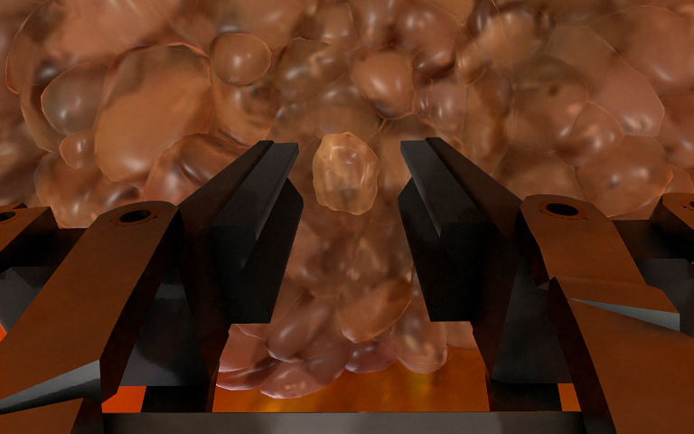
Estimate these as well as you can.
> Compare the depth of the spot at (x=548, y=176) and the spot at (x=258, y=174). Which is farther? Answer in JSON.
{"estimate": "spot at (x=548, y=176)"}
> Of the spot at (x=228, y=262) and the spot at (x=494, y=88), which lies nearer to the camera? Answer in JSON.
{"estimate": "spot at (x=228, y=262)"}
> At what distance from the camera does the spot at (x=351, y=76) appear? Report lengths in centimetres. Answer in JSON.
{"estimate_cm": 11.7}
